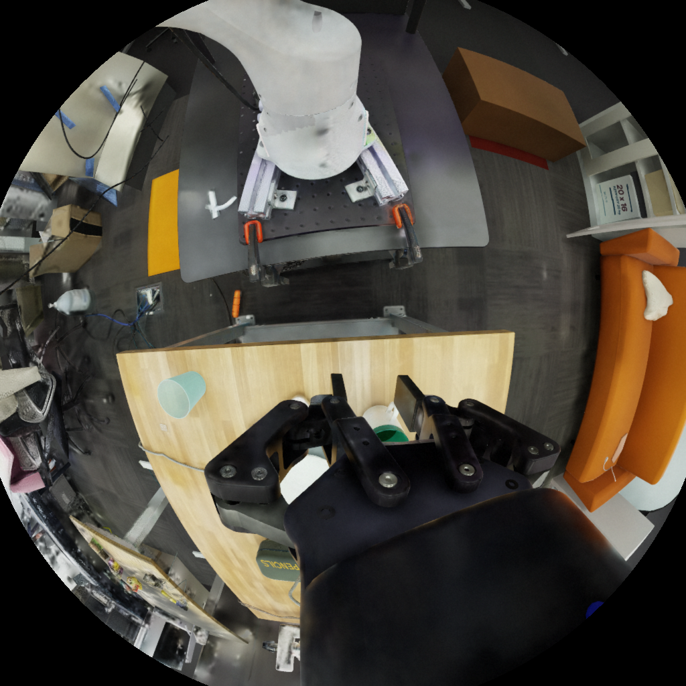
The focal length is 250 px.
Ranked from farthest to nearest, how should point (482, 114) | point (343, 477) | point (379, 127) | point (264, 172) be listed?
point (482, 114) > point (379, 127) > point (264, 172) > point (343, 477)

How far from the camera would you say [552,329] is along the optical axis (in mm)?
1179

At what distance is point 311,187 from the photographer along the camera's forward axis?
1.225 ft

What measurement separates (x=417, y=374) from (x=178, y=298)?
4.034 feet

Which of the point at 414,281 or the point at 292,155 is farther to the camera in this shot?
the point at 414,281

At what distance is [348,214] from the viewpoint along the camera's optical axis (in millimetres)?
385

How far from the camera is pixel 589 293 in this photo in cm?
113.2

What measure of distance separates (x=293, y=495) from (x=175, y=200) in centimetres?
145.5

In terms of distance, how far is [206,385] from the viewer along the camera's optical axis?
45.6 cm

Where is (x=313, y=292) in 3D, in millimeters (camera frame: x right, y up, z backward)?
(-132, 229, -1129)

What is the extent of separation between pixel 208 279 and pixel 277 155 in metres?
1.00

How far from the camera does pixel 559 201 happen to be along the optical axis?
39.95 inches

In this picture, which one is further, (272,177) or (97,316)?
(97,316)

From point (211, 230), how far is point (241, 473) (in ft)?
1.52

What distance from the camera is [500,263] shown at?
110.4 centimetres

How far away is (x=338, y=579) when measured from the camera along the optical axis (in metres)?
0.03

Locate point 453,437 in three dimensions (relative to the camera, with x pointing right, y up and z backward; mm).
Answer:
(41, -35, -83)
